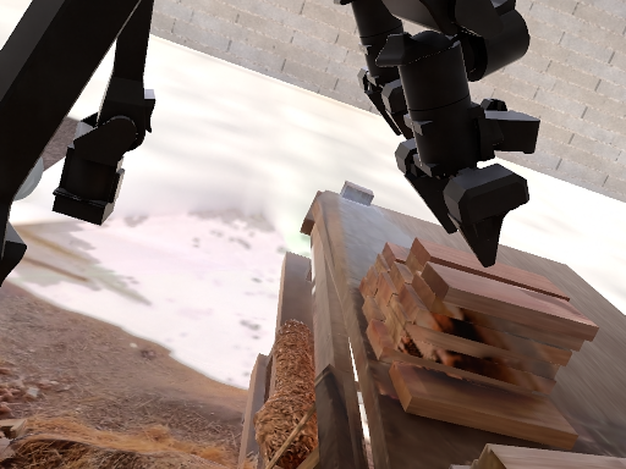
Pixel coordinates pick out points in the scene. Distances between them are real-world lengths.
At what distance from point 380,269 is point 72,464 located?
2.383 feet

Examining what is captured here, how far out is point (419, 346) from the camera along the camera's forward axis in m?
0.73

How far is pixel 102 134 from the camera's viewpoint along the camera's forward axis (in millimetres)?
755

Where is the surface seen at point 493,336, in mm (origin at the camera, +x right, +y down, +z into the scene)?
(204, 116, 730)

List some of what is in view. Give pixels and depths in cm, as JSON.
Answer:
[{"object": "orange-brown plank", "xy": [512, 419], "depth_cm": 66.8}]

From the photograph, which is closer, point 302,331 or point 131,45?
point 131,45

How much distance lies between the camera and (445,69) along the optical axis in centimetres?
54.9

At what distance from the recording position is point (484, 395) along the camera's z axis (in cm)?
70.0

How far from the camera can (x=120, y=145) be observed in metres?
0.77

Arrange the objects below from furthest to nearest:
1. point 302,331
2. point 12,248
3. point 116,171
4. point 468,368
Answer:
point 302,331, point 116,171, point 468,368, point 12,248

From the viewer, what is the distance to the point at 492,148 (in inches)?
22.91

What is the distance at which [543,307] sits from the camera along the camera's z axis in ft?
2.42

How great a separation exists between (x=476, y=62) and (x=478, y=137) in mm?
68

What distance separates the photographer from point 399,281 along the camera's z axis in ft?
2.64

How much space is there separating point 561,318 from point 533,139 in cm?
23.7

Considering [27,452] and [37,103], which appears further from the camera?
[27,452]

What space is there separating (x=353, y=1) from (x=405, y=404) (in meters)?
0.49

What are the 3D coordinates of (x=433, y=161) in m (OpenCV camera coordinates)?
(0.110, -0.066, 0.588)
